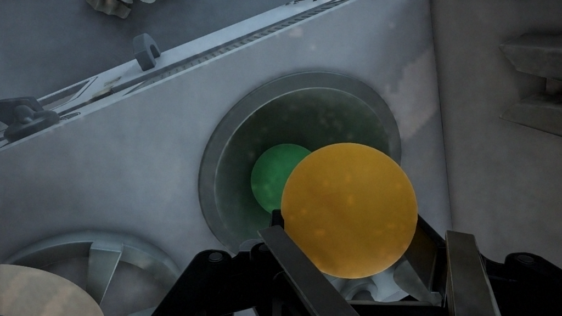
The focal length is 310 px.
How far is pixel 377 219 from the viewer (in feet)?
0.41

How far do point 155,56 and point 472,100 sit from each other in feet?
1.10

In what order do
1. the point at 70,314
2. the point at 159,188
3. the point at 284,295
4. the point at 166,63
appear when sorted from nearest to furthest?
the point at 284,295, the point at 70,314, the point at 159,188, the point at 166,63

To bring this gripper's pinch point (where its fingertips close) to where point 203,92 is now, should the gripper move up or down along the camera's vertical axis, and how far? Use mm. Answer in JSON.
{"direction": "up", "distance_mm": 76}

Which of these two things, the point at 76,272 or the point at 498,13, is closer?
the point at 498,13

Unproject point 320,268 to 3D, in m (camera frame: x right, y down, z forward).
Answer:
(0.018, 0.050, 0.142)

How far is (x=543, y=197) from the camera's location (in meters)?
0.20

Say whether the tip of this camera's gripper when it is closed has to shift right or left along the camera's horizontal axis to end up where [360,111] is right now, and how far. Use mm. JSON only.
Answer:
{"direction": "right", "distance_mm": 32}

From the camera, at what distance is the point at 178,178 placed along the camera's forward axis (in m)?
0.21

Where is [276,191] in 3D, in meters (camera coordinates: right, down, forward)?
(-0.003, 0.026, 0.246)

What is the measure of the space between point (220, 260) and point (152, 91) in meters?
0.12

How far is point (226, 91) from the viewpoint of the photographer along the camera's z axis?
201mm

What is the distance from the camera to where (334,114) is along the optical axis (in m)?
0.28

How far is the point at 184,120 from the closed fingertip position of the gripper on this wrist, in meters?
0.12

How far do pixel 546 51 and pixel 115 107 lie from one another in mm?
224

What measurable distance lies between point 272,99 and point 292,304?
0.15 meters

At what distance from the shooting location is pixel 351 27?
209 millimetres

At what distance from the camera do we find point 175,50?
379mm

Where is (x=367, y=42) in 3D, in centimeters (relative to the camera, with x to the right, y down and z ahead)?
(5.9, -7.9, 21.6)

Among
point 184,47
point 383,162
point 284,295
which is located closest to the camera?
point 284,295

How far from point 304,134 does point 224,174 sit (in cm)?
8.7

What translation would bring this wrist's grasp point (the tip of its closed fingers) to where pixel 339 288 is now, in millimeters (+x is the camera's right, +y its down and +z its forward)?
(20, 82, 110)

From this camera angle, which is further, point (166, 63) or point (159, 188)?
point (166, 63)

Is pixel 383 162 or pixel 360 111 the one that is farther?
pixel 360 111

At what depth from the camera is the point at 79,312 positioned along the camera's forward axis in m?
0.17

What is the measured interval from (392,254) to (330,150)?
0.170 ft

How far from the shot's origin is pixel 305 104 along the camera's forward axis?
27.1 centimetres
